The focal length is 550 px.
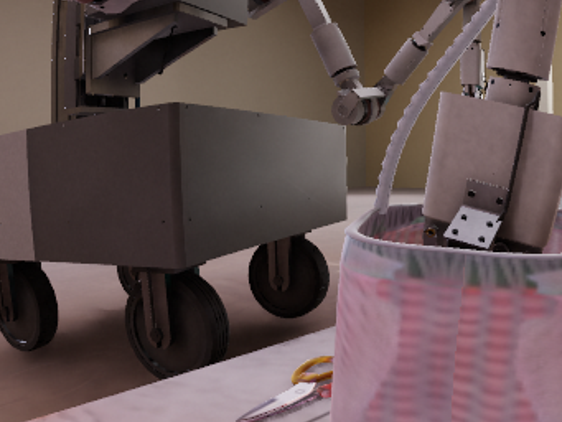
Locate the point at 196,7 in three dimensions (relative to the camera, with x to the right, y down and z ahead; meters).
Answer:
(-0.148, -0.347, 0.893)

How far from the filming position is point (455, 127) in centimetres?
32.1

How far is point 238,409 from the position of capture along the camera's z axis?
527mm

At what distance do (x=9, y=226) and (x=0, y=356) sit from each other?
1.022ft

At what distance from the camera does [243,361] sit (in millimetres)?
667

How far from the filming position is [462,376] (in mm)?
268

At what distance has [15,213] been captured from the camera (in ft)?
2.543

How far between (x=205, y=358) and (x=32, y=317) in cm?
39.0

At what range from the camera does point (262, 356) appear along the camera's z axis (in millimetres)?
682

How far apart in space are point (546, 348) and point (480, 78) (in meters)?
0.921

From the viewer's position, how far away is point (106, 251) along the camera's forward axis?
68.8 cm

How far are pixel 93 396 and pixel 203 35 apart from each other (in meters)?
0.649

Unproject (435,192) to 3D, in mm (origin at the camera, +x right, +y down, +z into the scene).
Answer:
(96, -13, 334)

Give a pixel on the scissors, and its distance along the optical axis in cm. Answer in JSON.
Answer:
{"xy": [309, 379], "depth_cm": 57.4}

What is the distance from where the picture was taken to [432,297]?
27.4 centimetres
